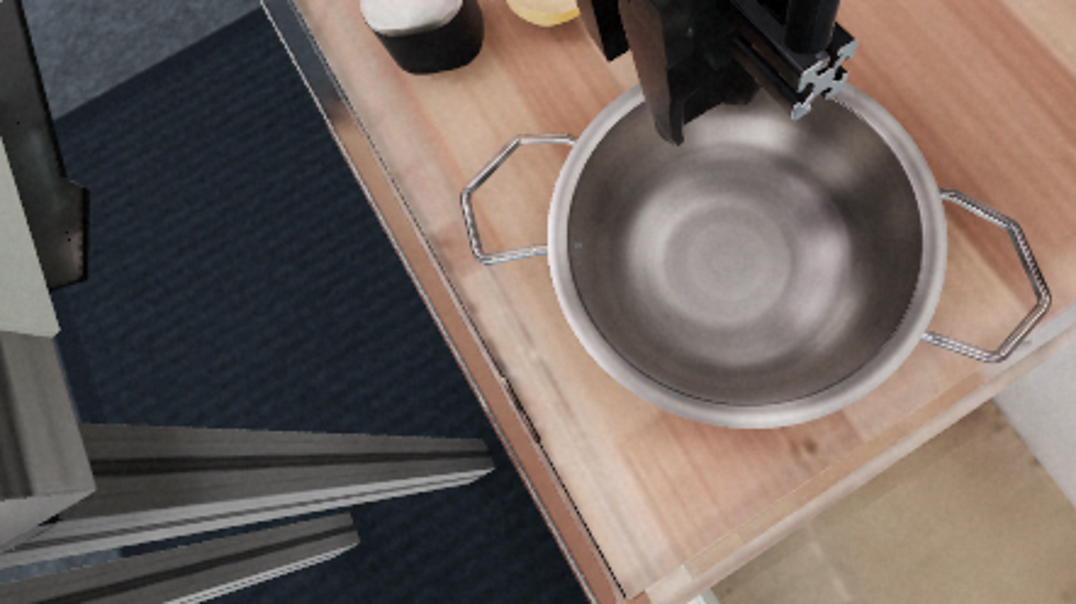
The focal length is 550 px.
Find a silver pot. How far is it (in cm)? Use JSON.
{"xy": [741, 332], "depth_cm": 15.5}
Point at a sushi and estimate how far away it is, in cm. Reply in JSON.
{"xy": [400, 8], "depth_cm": 16.8}
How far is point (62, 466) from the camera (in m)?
0.151
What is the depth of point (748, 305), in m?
0.158
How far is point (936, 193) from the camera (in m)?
0.131
